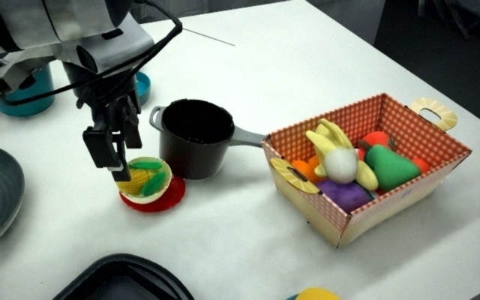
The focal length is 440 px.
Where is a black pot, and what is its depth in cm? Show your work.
Pixel: (194, 135)
Edges: (198, 99), (219, 170)
Apparent size = √((219 - 198)² + (170 - 99)²) = 74 px
Actual size ≈ 12.2 cm
Distance from the camera = focal length · actual size / apparent size = 440 · 12.2 / 74 = 72.5 cm
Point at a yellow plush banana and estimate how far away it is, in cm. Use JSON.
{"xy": [338, 145], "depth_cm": 64.8}
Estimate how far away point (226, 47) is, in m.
1.055
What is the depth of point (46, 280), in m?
0.561
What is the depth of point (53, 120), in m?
0.803
